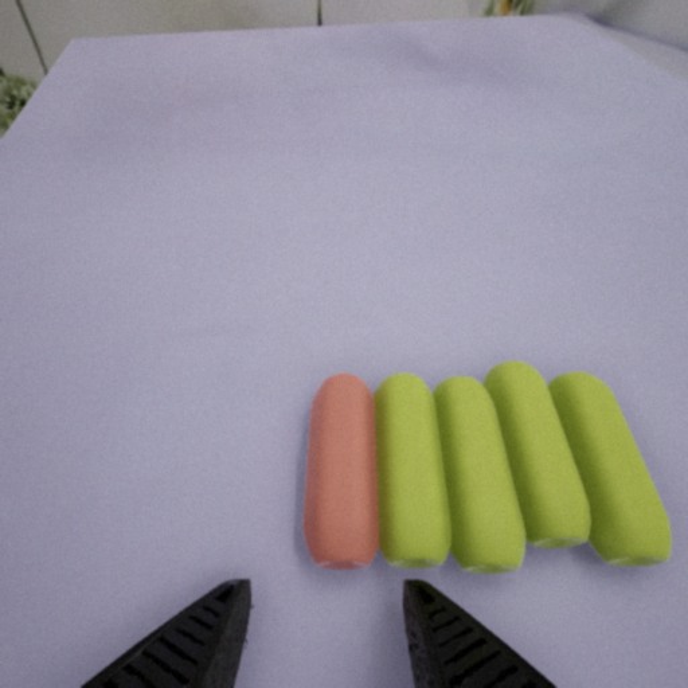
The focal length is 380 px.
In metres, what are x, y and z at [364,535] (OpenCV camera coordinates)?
(0.005, 0.045, 0.091)

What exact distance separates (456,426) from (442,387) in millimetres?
15

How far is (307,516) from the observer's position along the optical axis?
3.84 inches

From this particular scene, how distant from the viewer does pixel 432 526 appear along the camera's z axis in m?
0.09

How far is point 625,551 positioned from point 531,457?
28 mm

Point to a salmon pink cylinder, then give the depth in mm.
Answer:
(341, 429), 106 mm

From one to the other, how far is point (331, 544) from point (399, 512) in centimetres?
1.8

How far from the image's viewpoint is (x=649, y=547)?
3.53 inches

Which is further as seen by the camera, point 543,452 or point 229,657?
point 543,452

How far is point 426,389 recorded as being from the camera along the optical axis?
0.12 m

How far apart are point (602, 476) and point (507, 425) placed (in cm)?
2.5

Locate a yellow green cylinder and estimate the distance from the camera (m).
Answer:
[551,492], 0.095 m

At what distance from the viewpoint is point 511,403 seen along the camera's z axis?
0.368ft

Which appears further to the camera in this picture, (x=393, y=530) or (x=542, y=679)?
(x=393, y=530)

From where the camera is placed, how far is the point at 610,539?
93mm

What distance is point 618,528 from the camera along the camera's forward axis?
92mm

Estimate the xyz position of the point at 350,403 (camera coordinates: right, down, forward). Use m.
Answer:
(0.002, 0.017, 0.111)

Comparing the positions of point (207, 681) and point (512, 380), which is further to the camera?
point (512, 380)

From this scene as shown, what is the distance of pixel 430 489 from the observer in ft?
0.31
